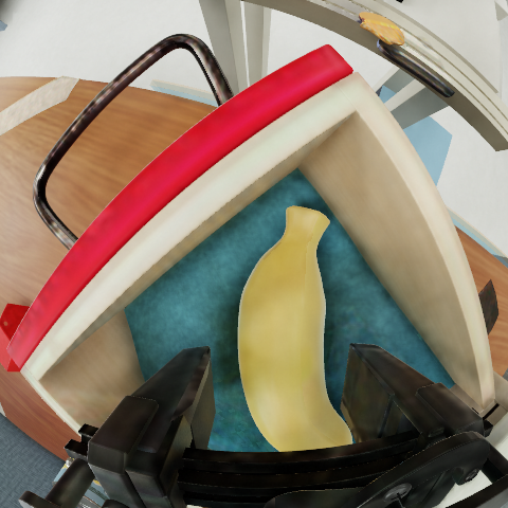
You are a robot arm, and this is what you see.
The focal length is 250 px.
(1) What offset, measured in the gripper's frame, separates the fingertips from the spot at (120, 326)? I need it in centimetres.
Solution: left: 6.9cm, up: 0.9cm, forward: 1.8cm
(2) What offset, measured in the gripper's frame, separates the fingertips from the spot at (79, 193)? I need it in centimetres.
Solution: left: 11.6cm, up: 7.6cm, forward: 5.1cm
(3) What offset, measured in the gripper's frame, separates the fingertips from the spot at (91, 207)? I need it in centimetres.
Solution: left: 10.7cm, up: 6.6cm, forward: 5.2cm
